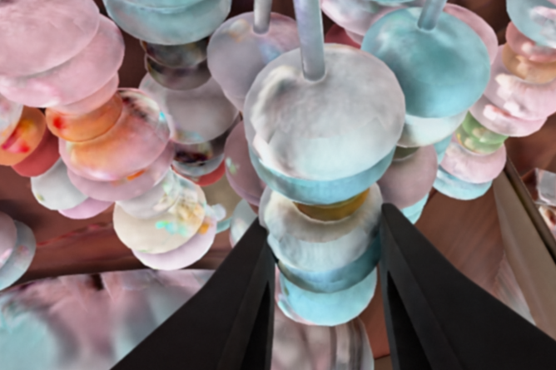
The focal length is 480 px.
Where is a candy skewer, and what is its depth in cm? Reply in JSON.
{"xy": [321, 164], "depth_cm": 7.1}
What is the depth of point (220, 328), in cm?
6.6
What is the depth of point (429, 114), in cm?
9.3
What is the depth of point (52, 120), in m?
0.107
